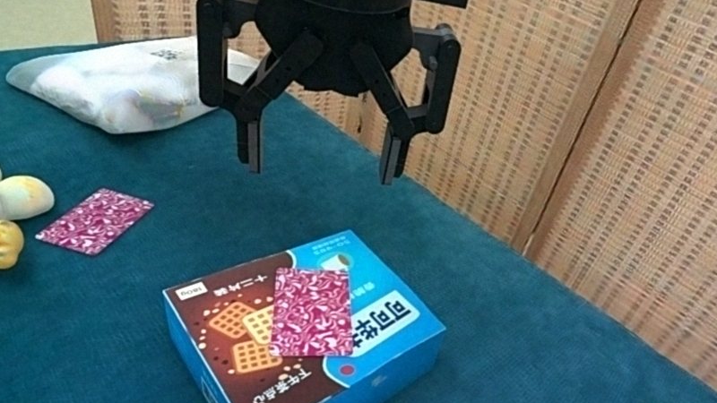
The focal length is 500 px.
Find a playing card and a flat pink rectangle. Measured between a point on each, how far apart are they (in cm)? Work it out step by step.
Playing card: at (325, 301), depth ≈ 38.6 cm
Flat pink rectangle: at (84, 228), depth ≈ 46.1 cm
Offset across the image ≈ 24.7 cm
Depth offset = 46.1 - 38.6 = 7.5 cm
Straight-line distance = sqrt(offset across the image^2 + depth offset^2) = sqrt(24.7^2 + 7.5^2) = 25.8 cm
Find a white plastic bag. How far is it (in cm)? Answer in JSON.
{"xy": [151, 69], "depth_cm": 62.1}
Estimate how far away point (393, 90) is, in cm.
28.5
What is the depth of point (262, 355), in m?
0.34
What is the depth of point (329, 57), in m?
0.27
